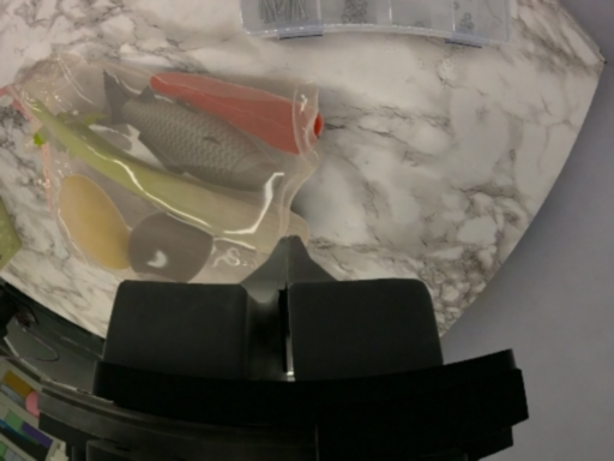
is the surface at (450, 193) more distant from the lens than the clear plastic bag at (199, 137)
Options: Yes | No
Yes
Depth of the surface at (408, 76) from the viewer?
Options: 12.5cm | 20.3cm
20.3cm
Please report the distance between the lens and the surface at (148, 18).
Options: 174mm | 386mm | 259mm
174mm
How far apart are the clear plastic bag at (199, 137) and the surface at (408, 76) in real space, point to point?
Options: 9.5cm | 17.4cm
17.4cm
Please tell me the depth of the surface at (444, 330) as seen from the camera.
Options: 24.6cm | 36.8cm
36.8cm
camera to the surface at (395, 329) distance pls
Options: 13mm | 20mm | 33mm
33mm
